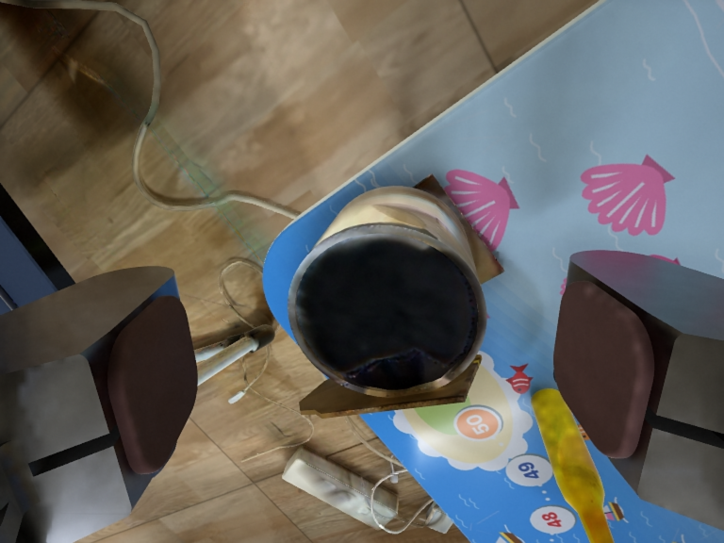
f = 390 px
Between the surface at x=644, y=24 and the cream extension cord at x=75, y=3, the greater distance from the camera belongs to the cream extension cord at x=75, y=3.
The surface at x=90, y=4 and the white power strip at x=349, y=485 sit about 67.5 cm from each other.
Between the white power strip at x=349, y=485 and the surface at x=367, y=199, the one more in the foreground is the surface at x=367, y=199.
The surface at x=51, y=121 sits 45.2 cm from the camera.
